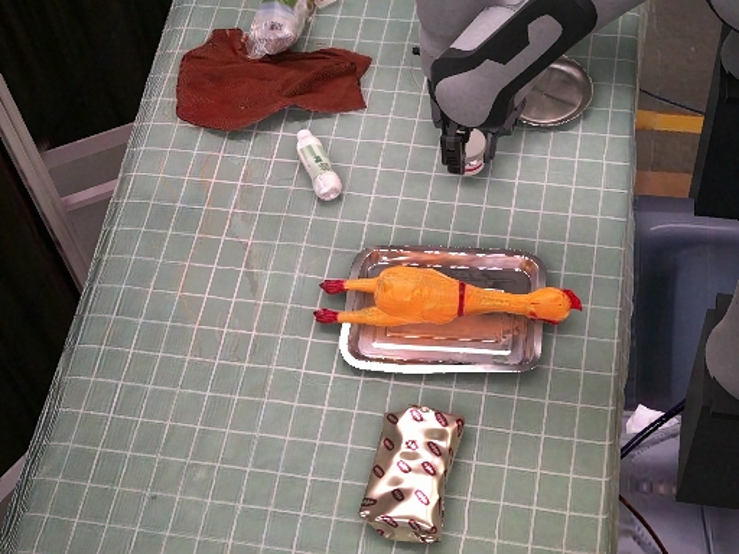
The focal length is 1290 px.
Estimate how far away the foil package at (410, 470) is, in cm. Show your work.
Actual size ≈ 16.4 cm
Edge pixels: (396, 540), (424, 407)
Size in pixels = sqrt((424 - 396)^2 + (540 - 407)^2) = 136 px
Depth = focal length * actual size / size in pixels = 1290 * 16.4 / 136 = 155.6 cm
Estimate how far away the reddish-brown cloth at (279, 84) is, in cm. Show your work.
Actual size ≈ 28.2 cm
Edge pixels: (179, 72), (362, 95)
Size in pixels = sqrt((362 - 179)^2 + (95 - 72)^2) = 184 px
Depth = focal length * actual size / size in pixels = 1290 * 28.2 / 184 = 197.7 cm
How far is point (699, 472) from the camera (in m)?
1.727
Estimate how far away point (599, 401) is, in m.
1.585
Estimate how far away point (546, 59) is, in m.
1.264
